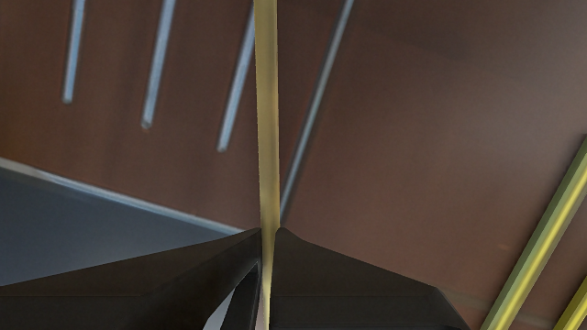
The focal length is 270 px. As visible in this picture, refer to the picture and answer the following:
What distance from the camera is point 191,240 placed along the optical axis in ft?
0.427

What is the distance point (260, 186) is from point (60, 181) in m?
0.101

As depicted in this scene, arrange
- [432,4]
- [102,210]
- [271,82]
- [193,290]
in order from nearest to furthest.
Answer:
[193,290] → [271,82] → [432,4] → [102,210]

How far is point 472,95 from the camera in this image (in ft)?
0.373

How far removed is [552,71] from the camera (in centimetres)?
11.1

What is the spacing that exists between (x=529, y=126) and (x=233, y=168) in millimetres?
130

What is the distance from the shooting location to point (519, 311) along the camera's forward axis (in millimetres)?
136

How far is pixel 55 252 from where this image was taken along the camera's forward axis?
133 millimetres

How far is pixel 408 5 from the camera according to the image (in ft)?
0.349

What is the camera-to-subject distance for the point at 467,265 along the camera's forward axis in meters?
0.131

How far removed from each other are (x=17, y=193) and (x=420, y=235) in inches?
7.48

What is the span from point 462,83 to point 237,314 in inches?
4.77

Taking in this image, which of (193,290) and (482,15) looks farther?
(482,15)

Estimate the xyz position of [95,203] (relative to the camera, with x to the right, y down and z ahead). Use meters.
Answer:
(-0.093, 0.018, 0.127)

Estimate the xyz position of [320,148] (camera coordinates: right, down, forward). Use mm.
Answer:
(12, -7, 120)

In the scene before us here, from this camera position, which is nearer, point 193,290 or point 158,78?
point 193,290

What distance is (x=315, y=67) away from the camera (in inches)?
4.41
